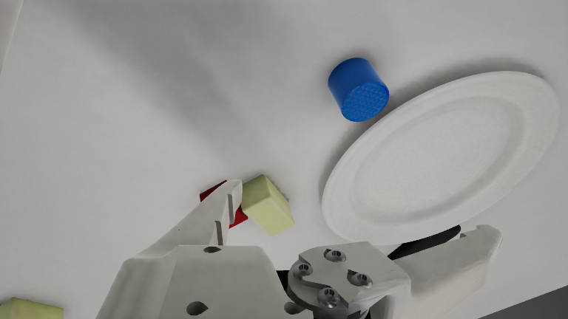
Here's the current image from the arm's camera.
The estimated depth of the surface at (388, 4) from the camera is 20.0 cm.
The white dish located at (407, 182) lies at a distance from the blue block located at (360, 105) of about 12.1 cm.
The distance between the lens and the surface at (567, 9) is 23.2 cm.
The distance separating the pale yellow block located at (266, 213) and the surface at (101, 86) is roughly 12.1 cm.
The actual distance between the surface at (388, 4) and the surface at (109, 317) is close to 17.5 cm.
